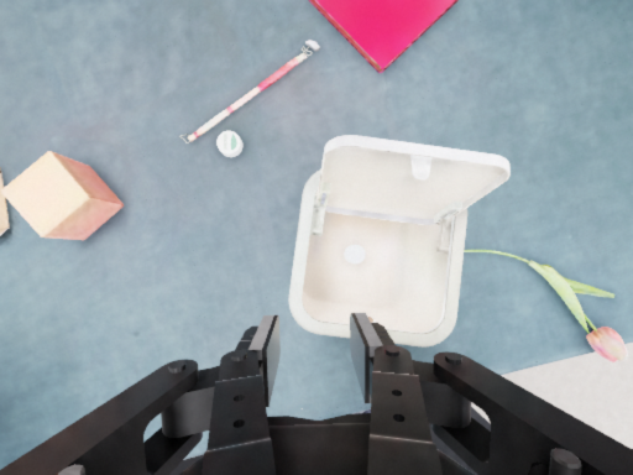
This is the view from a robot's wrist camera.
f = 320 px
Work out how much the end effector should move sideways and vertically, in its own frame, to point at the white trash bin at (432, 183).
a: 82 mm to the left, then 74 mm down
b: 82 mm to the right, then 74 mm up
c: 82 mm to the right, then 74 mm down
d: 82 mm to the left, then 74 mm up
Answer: b
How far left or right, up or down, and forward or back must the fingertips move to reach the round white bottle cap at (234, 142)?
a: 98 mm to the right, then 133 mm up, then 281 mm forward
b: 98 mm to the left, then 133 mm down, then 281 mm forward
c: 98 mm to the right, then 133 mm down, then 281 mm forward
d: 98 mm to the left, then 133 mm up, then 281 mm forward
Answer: d
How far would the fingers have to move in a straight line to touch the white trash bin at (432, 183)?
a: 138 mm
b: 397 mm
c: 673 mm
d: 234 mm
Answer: a
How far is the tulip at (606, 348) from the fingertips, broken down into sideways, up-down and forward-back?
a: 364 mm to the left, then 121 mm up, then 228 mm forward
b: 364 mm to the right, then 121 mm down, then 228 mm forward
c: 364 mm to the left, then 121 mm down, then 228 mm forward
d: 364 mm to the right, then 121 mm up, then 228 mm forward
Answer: b
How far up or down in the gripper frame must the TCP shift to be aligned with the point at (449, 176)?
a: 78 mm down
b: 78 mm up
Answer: b
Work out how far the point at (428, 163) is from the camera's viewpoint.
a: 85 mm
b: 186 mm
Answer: b
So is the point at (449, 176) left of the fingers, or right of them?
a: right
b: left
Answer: a
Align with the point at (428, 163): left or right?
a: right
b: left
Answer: a
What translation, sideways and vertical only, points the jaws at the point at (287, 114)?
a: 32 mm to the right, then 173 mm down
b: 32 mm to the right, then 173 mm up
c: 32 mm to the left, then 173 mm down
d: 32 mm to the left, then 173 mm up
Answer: d
